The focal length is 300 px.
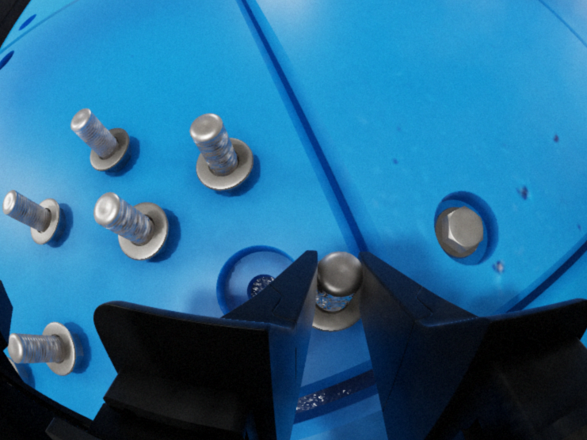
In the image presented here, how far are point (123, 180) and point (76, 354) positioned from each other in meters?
0.113

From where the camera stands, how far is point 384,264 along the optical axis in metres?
0.091

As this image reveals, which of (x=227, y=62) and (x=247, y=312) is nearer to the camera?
(x=247, y=312)

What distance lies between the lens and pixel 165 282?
15.0 cm

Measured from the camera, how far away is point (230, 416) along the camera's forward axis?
0.036 metres

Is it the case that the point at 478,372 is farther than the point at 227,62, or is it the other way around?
the point at 227,62

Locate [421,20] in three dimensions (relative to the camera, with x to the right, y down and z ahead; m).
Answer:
(0.117, -0.181, 0.211)

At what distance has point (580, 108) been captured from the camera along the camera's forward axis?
0.175 metres

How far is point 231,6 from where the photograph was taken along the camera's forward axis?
227mm

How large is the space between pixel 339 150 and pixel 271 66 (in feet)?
0.302

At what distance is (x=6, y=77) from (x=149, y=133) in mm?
335

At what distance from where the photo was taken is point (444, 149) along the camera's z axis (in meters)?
0.167

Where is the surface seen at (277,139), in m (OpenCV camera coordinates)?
(-0.010, -0.048, 0.174)

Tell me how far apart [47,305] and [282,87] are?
0.225 meters

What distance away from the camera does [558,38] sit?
0.211 metres

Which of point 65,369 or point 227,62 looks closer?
point 65,369

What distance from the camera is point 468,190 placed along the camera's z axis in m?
0.157
